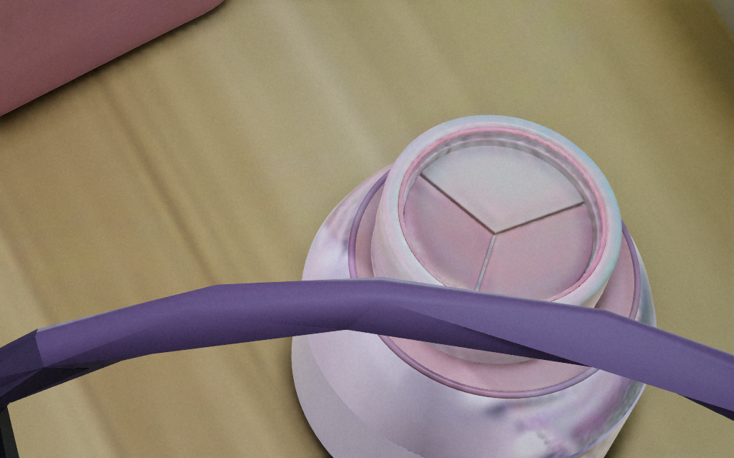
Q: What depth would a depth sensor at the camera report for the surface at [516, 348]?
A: I'd say 272 mm.
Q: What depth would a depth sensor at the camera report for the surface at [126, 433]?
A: I'd say 514 mm.
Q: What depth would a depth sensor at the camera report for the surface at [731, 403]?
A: I'd say 268 mm.
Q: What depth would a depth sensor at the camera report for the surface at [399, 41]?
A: I'd say 579 mm.
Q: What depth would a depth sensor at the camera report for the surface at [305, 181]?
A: I'd say 554 mm.
